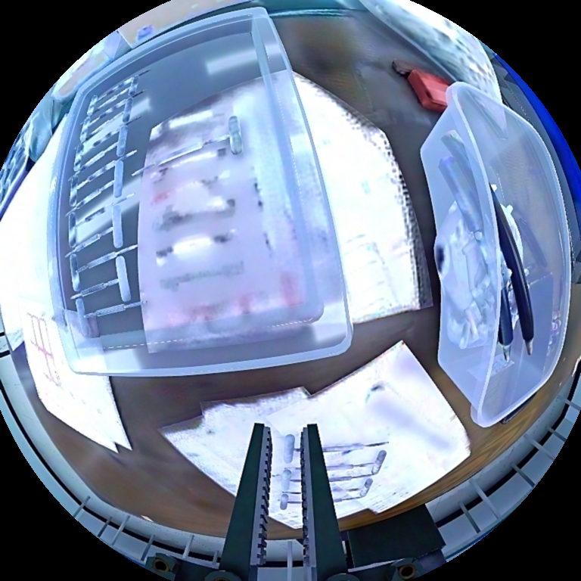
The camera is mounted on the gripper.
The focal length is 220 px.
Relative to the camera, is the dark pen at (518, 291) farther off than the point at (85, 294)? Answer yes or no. No
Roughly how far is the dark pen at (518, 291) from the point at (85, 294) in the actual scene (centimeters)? roughly 30 centimeters
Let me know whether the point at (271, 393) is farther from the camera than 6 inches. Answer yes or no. No
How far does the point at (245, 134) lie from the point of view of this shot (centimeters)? It's 11 centimeters away.
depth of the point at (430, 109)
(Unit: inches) Looks like 4 inches.
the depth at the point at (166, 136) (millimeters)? 105 millimeters from the camera.
